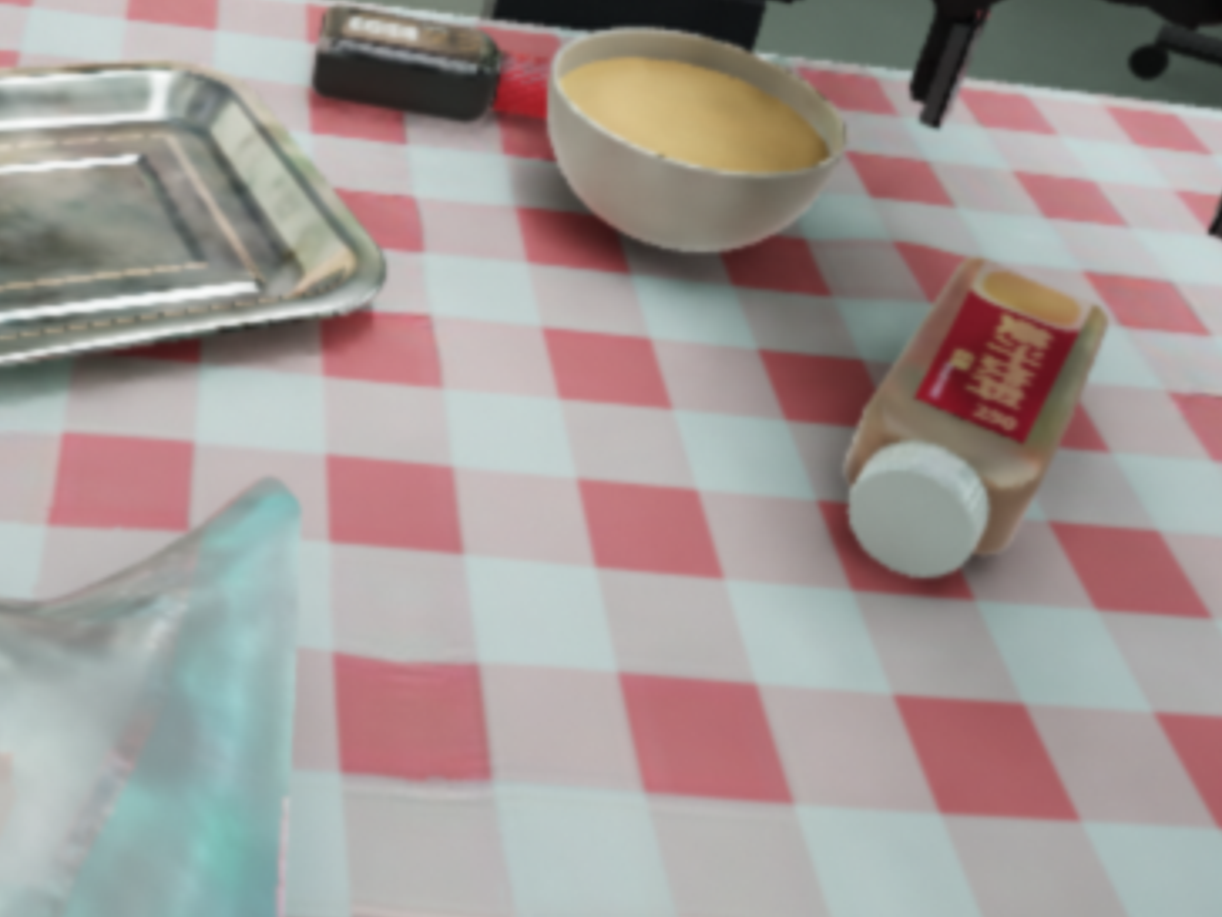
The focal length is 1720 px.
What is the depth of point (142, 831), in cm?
36.7
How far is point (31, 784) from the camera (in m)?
0.365
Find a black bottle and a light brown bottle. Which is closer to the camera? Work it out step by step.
Black bottle: at (401, 55), depth ≈ 71.8 cm
Light brown bottle: at (1028, 354), depth ≈ 58.8 cm
Comparison: 58.8 < 71.8
Closer to the camera: light brown bottle
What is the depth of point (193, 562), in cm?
43.1
